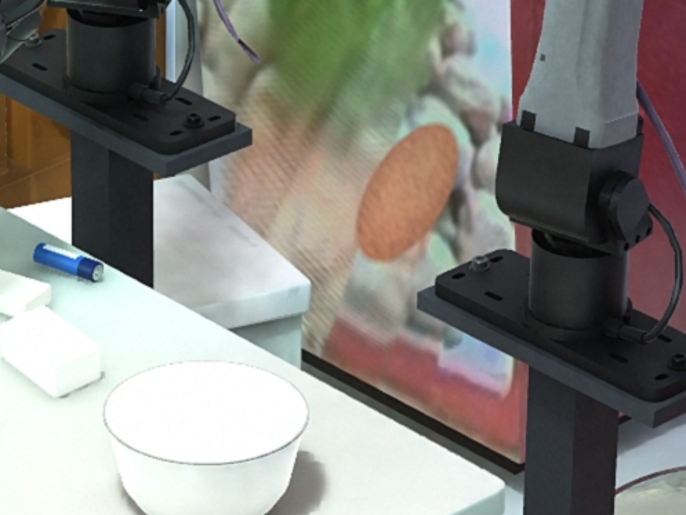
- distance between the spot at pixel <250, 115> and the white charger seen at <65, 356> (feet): 3
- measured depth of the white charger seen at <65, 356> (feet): 9
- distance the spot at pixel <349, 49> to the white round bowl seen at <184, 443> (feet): 3
